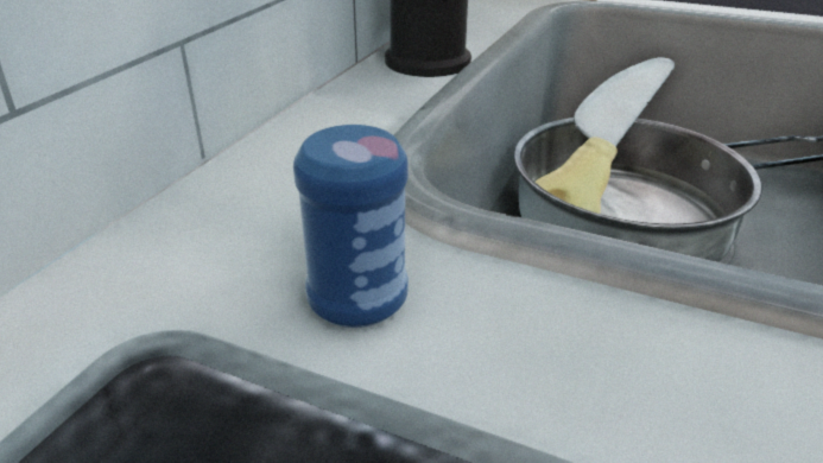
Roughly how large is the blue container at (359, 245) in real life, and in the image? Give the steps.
Physical size ~ 4.0 cm
Opposite edges: (350, 124), (350, 327)
Size in pixels = 327 - 124 = 203 px
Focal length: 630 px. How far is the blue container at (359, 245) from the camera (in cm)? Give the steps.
Depth = focal length * physical size / size in pixels = 630 * 4.0 / 203 = 12.4 cm
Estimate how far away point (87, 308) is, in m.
0.132
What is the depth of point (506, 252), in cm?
14.7
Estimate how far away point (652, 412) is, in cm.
11.0
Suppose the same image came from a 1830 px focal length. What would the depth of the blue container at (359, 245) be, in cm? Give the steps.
Depth = focal length * physical size / size in pixels = 1830 * 4.0 / 203 = 36.1 cm
